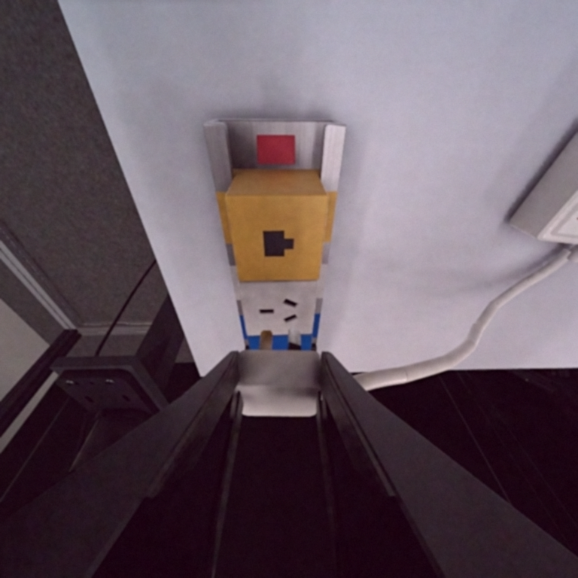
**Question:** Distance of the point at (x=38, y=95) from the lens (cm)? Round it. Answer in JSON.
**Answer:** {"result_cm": 56}

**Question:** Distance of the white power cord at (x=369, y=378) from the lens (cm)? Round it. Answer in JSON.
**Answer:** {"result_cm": 10}

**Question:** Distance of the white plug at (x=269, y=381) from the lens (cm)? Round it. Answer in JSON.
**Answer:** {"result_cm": 9}

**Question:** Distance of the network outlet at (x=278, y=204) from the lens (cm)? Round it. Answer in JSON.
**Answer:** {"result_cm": 10}

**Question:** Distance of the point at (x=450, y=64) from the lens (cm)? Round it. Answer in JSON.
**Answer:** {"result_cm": 11}

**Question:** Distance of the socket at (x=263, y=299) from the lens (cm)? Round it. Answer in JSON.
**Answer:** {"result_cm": 13}

